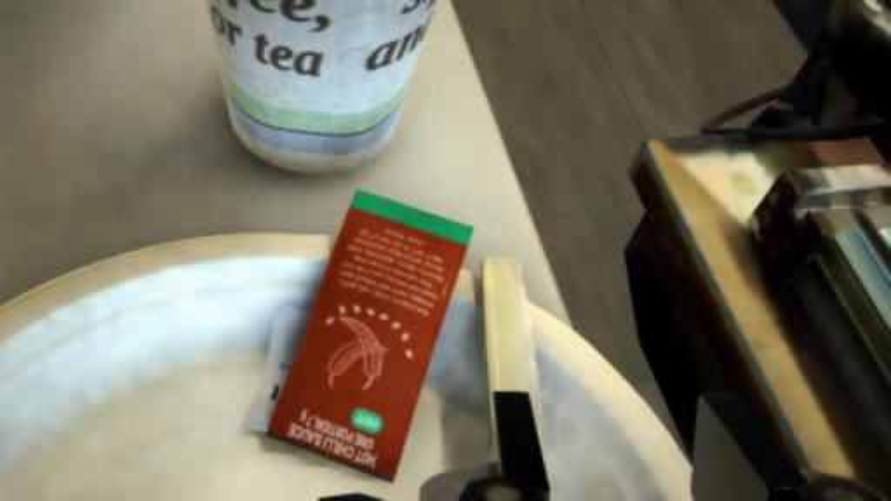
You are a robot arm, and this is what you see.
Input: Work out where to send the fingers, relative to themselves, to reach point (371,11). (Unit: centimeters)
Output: Go 5.1 cm to the left, 8.2 cm up and 9.1 cm forward.
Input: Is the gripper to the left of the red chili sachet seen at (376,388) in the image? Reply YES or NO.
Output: NO
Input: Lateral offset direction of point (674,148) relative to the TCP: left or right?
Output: Going by the photo, right.
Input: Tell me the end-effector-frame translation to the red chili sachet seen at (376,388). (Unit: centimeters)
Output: In the end effector's own frame, reaching the red chili sachet seen at (376,388) takes a move of 5.0 cm to the left, 1.8 cm down and 7.0 cm forward.
